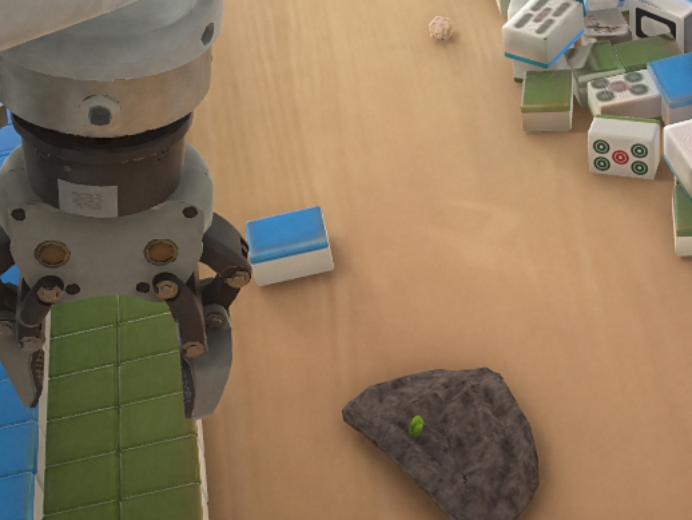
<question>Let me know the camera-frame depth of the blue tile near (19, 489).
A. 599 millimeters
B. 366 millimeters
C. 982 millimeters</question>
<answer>A. 599 millimeters</answer>
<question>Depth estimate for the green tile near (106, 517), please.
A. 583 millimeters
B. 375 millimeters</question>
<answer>A. 583 millimeters</answer>
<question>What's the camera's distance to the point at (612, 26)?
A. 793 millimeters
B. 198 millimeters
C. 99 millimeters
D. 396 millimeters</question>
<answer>A. 793 millimeters</answer>
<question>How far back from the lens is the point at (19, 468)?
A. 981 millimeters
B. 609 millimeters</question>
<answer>B. 609 millimeters</answer>
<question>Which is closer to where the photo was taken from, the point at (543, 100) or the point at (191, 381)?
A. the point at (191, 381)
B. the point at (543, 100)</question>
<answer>A. the point at (191, 381)</answer>
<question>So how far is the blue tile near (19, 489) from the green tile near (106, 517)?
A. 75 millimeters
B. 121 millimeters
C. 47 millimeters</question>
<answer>C. 47 millimeters</answer>
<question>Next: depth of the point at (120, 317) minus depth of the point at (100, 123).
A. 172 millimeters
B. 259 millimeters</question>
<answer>B. 259 millimeters</answer>
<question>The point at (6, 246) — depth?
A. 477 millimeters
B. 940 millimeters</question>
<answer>A. 477 millimeters</answer>
